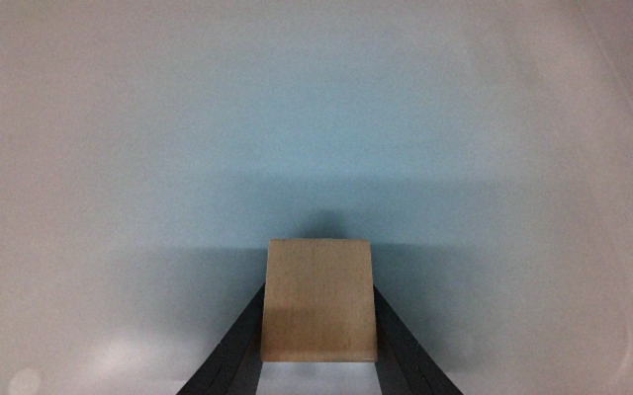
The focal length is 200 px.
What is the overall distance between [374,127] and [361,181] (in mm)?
46

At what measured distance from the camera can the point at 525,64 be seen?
17.7 centimetres

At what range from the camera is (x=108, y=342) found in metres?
0.12

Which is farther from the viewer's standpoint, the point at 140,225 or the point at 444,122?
the point at 444,122

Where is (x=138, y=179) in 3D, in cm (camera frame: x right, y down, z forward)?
(-12.6, -1.3, 14.3)

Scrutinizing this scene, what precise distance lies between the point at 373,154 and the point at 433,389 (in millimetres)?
129

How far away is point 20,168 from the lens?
14.3cm

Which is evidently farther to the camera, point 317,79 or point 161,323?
point 317,79

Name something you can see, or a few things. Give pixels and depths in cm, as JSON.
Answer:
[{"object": "wooden cube", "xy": [327, 292], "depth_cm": 8.3}]

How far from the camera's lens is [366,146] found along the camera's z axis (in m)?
0.15

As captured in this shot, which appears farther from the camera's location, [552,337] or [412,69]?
[412,69]

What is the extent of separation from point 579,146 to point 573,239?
76mm

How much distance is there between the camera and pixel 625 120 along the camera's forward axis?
0.485 ft

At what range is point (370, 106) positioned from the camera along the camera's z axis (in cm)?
16.3

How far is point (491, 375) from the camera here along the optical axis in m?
0.12

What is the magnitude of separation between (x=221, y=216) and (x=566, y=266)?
235mm

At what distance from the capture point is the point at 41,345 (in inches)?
4.63

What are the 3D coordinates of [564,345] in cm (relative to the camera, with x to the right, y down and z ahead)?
(15.2, 9.1, 12.5)
